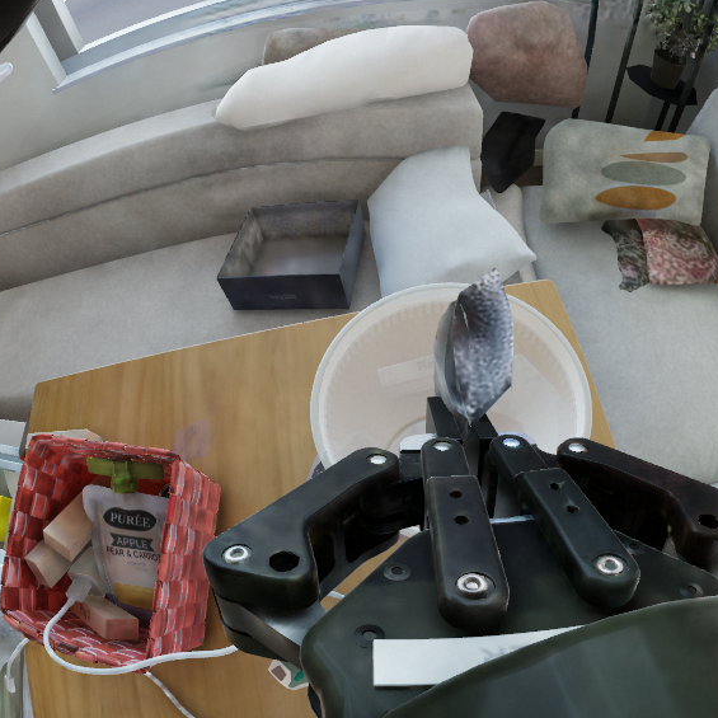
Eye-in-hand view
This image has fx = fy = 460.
- lateral correction for the block at <61, 539> (centimeters; positive means right): -23.5
- Wrist image vertical direction from the gripper's centerline for the block at <61, 539>: down
- depth to the block at <61, 539> (centimeters): 23.4
